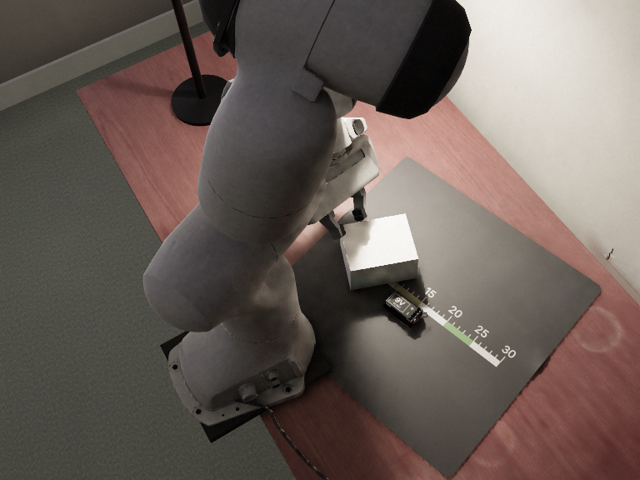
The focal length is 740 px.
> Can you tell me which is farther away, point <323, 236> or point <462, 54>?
Point <323, 236>.
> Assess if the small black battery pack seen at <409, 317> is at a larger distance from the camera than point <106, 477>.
No.
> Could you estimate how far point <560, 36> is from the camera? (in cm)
~104.0 cm.
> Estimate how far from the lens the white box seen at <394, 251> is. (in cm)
~113.3 cm.
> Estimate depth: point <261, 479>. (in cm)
~176.4 cm.
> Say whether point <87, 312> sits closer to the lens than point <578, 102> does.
No.
